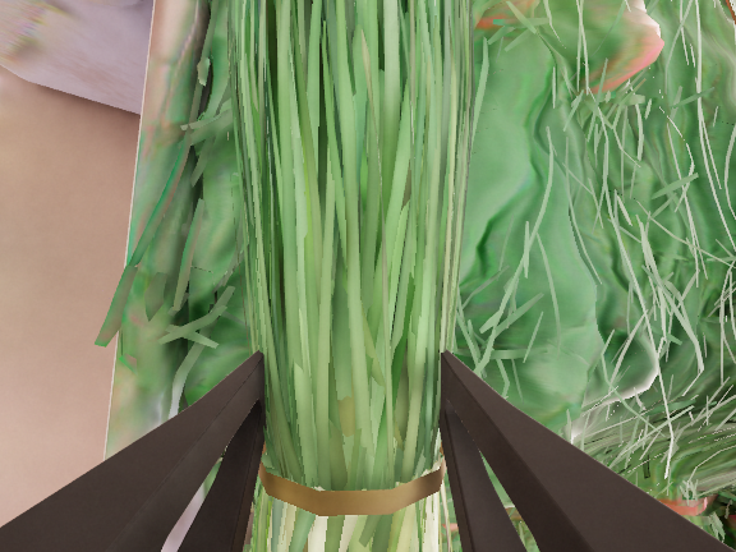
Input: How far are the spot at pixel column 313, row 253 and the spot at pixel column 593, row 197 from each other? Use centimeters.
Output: 15.7 centimeters
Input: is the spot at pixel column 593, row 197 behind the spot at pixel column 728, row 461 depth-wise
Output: nope
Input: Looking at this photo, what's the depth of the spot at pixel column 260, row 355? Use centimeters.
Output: 10.0 centimeters
